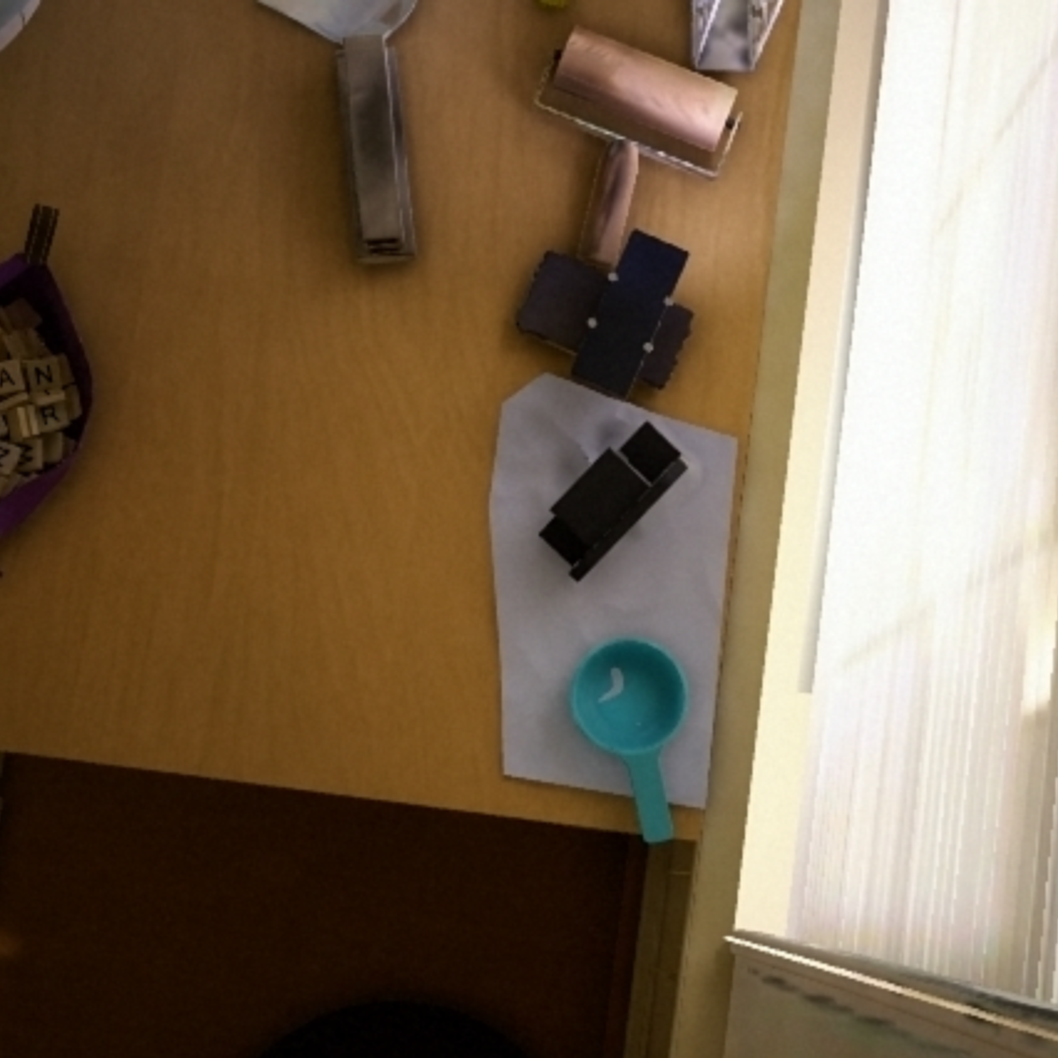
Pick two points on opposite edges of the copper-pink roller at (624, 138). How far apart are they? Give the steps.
Physical span ≈ 13.4 cm
Endpoints: (578, 254), (657, 57)
Apparent span = √((657 - 578)² + (254 - 57)²) = 212 px
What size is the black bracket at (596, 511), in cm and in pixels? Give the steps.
Physical span ≈ 9.9 cm
Endpoints: (556, 552), (667, 441)
Apparent span = √((667 - 556)² + (552 - 441)²) = 157 px
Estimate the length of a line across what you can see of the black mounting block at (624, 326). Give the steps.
Physical span ≈ 10.0 cm
Endpoints: (597, 387), (662, 241)
Apparent span = √((662 - 597)² + (387 - 241)²) = 160 px
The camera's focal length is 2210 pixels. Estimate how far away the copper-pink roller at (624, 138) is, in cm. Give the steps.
Distance from the camera = focal length × physical span / apparent span = 2210 × 13.4 / 212 = 139.7 cm
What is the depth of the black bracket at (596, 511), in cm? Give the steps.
Distance from the camera = focal length × physical span / apparent span = 2210 × 9.9 / 157 = 139.4 cm
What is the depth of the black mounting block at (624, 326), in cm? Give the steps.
Distance from the camera = focal length × physical span / apparent span = 2210 × 10.0 / 160 = 138.1 cm
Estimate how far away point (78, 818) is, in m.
2.070
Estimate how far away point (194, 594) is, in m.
1.368
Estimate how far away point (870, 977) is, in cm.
90.9
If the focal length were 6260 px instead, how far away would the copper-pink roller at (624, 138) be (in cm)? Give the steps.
Distance from the camera = focal length × physical span / apparent span = 6260 × 13.4 / 212 = 395.7 cm
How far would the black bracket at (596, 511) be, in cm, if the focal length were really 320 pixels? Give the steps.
Distance from the camera = focal length × physical span / apparent span = 320 × 9.9 / 157 = 20.2 cm
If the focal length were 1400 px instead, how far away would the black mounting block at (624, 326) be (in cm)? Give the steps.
Distance from the camera = focal length × physical span / apparent span = 1400 × 10.0 / 160 = 87.5 cm
